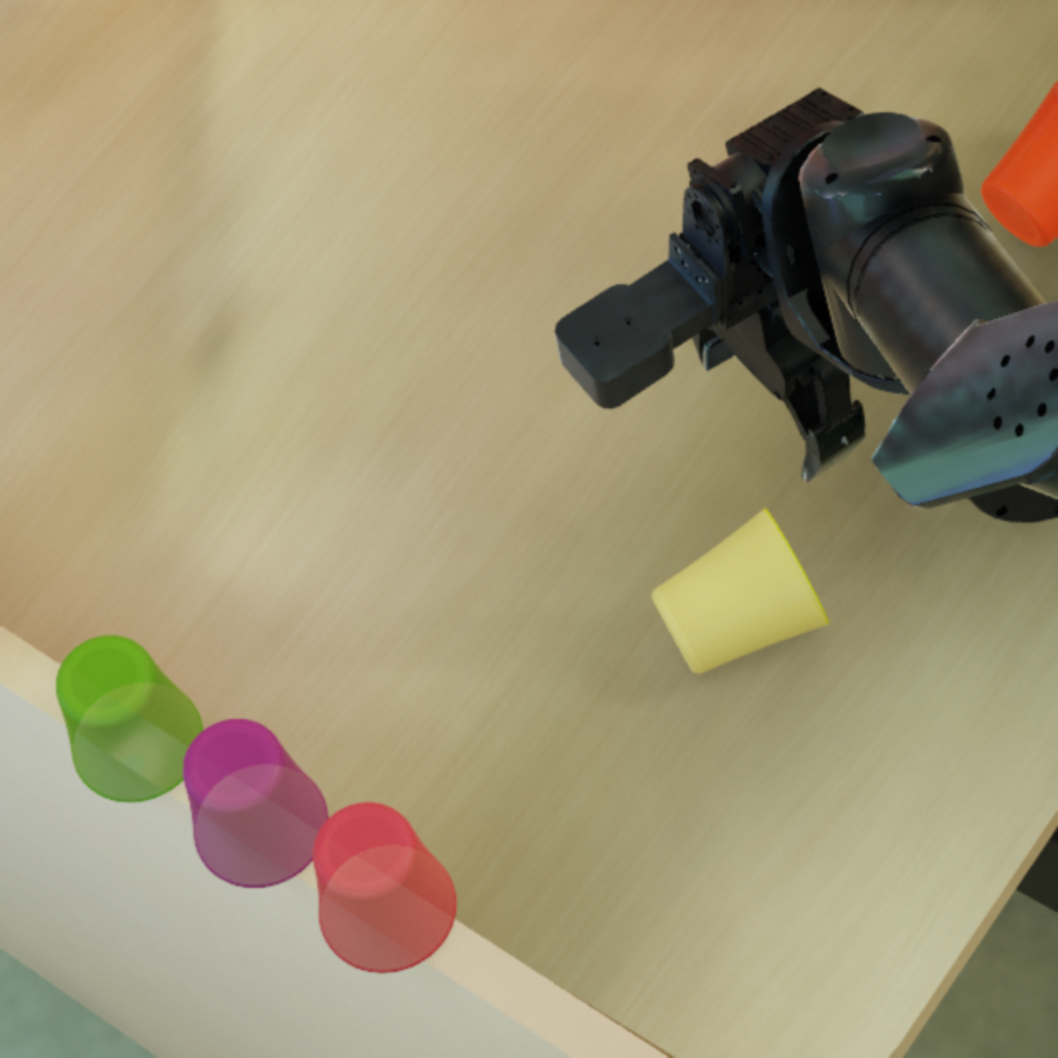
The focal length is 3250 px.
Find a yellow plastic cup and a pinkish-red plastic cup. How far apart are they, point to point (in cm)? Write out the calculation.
Yellow plastic cup: at (744, 619), depth ≈ 185.4 cm
Pinkish-red plastic cup: at (399, 929), depth ≈ 173.9 cm
Difference in the image plane ≈ 25.2 cm
Depth difference = 185.4 − 173.9 = 11.5 cm
Total distance = √(difference in the image plane² + depth difference²) = √(25.2² + 11.5²) = 27.7 cm
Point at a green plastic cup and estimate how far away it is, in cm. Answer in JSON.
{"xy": [111, 754], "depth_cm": 180.0}
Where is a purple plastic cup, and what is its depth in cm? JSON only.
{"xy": [262, 795], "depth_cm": 174.0}
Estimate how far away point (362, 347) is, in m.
2.04
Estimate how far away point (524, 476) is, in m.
1.98
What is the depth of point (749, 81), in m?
2.10
